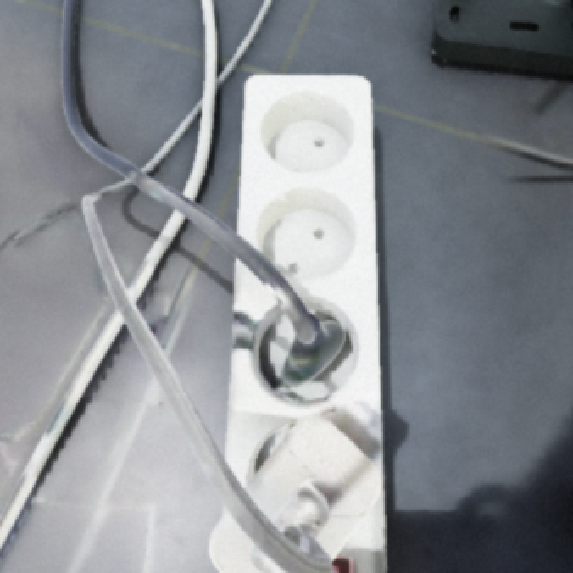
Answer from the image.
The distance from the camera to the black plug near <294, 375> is 0.14m.
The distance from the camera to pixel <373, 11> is 0.25m.
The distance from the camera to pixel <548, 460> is 0.16m.
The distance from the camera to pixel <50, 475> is 0.17m.
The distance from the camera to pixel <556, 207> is 0.20m.
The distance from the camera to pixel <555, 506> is 0.16m.
